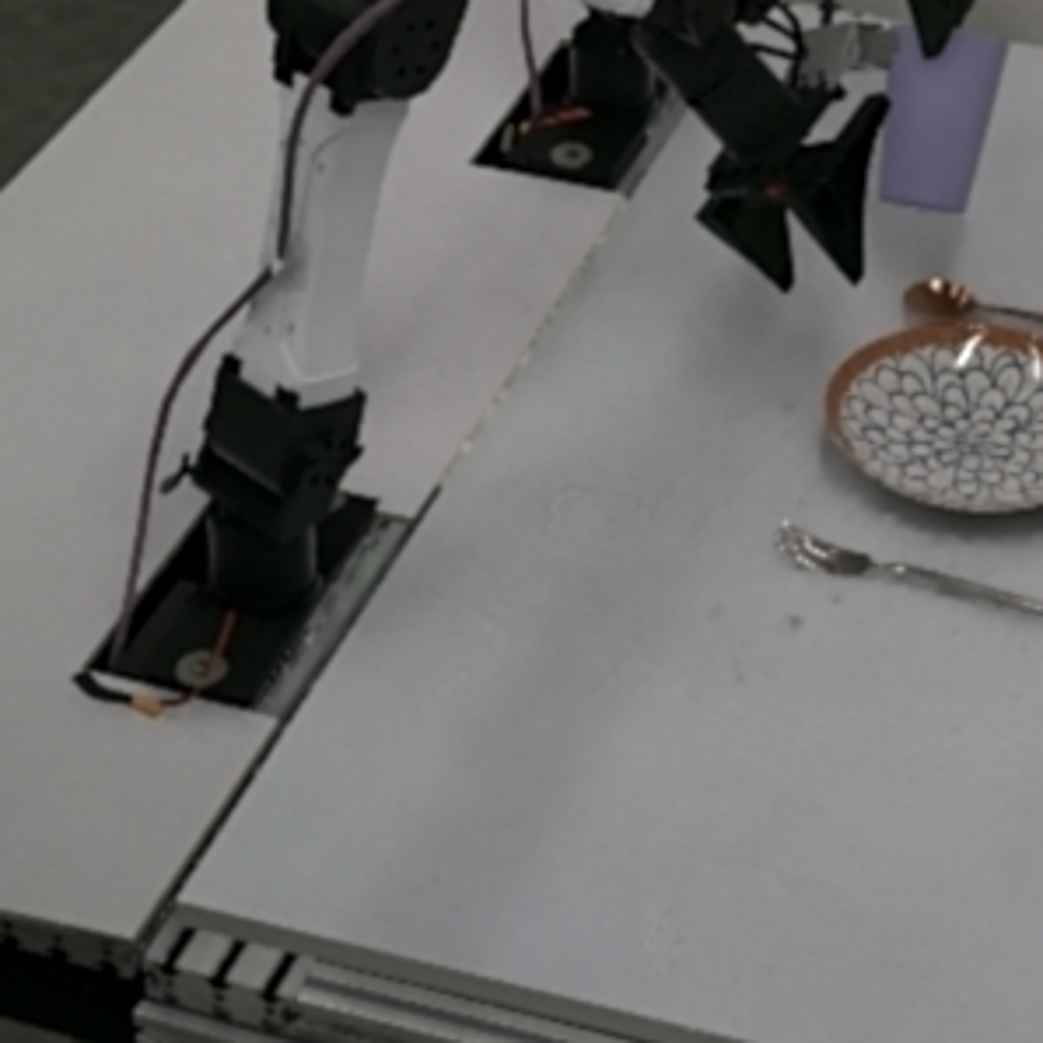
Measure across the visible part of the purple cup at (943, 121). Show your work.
True size ≈ 12.0 cm
Endpoints: (936, 212), (950, 38)
Apparent size = √((950 - 936)² + (212 - 38)²) = 175 px
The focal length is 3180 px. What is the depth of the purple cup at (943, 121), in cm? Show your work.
Distance from the camera = focal length · true size / apparent size = 3180 · 12.0 / 175 = 218.1 cm
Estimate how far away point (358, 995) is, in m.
1.713
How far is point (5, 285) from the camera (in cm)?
221.7
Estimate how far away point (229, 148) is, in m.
2.374
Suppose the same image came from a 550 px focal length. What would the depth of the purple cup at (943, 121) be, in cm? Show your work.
Distance from the camera = focal length · true size / apparent size = 550 · 12.0 / 175 = 37.7 cm
